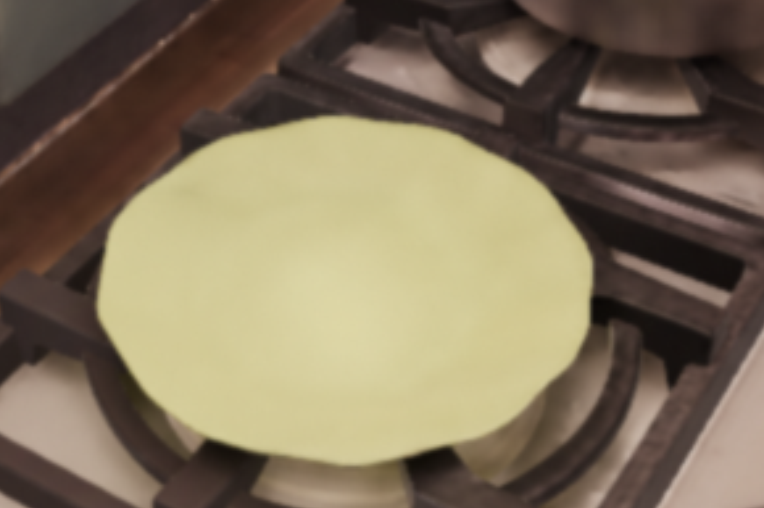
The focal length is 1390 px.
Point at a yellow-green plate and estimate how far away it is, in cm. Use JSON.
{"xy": [417, 282], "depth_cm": 27.8}
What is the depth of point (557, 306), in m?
0.265
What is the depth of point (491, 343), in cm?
26.3
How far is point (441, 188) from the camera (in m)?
0.292
